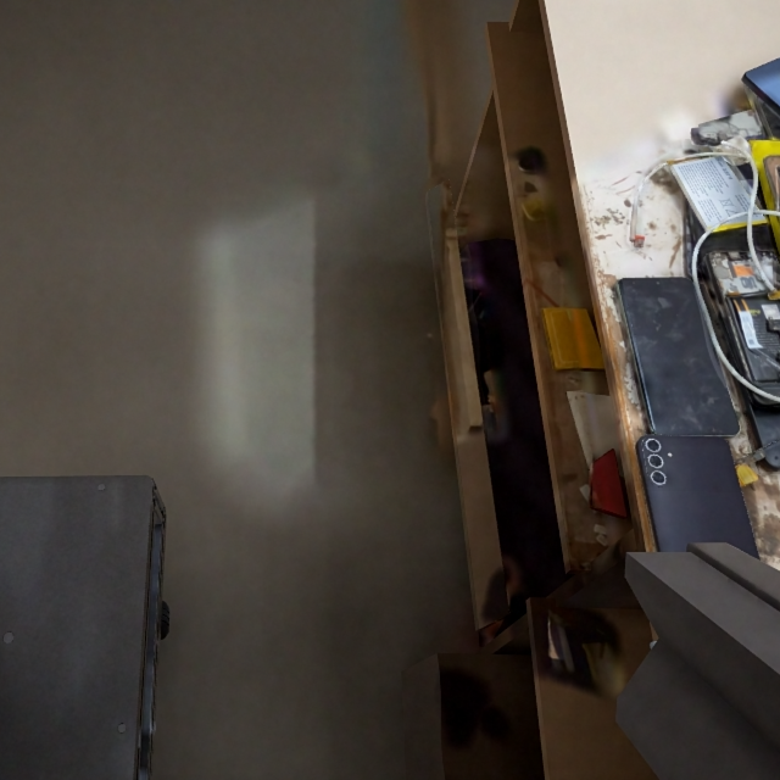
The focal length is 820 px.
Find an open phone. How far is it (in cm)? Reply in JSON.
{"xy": [767, 351], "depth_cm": 68.7}
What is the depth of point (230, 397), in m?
1.50
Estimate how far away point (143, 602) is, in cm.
92.0
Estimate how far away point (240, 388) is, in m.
1.50
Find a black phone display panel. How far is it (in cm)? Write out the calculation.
Position in the image: (647, 306)
Endpoints: (632, 368), (715, 350)
Span in pixels = √((715 − 632)² + (368 − 350)²) = 85 px
Physical span ≈ 7.4 cm
Depth = focal length × physical span ÷ span in pixels = 820 × 7.4 ÷ 85 = 71.4 cm
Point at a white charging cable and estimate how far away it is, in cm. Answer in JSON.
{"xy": [774, 295], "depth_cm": 70.0}
